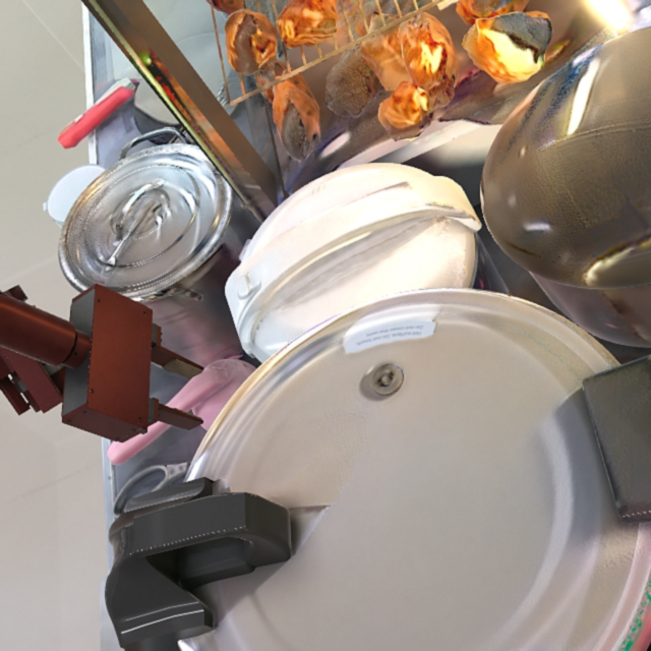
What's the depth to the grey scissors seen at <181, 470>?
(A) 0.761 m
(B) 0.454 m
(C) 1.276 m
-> (C)
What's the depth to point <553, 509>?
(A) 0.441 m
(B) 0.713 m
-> (B)
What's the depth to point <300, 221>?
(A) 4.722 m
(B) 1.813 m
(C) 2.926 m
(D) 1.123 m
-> (D)
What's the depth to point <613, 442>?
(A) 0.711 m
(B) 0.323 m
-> (A)
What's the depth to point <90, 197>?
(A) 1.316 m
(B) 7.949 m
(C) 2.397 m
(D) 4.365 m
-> (A)
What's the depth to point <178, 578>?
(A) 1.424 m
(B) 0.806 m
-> (B)
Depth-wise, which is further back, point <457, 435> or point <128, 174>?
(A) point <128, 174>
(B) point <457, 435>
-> (A)
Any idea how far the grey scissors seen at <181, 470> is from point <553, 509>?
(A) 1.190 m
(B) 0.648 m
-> (B)
